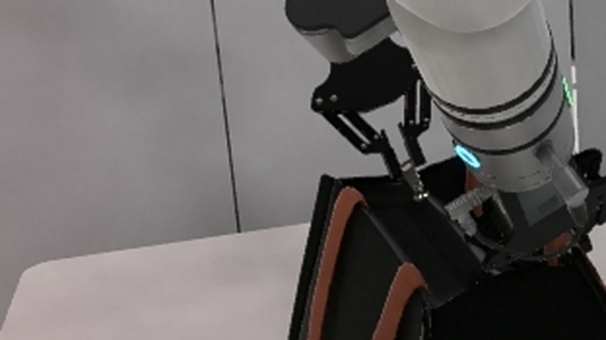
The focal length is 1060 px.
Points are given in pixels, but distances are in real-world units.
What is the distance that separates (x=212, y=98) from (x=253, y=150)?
0.247ft

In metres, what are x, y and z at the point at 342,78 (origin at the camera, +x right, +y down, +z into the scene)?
(0.027, -0.062, 0.724)

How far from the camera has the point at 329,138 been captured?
1.21 meters

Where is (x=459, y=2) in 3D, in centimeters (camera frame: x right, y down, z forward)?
(4.8, -5.1, 32.2)

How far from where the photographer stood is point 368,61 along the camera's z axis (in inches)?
28.52

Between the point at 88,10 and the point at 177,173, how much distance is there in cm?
20.5

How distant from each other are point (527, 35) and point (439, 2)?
0.09 metres

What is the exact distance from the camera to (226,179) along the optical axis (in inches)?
48.39

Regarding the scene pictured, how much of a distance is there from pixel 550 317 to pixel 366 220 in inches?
6.24

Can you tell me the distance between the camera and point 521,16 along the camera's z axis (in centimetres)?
38.8

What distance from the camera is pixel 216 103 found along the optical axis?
3.948ft

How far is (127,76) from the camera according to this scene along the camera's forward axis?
3.913 ft

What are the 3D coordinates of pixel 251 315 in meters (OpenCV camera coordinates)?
(-0.044, 0.128, 0.964)

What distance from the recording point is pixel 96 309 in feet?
3.34

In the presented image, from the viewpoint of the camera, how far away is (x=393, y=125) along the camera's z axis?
1209mm

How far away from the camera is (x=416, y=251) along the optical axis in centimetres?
67.2
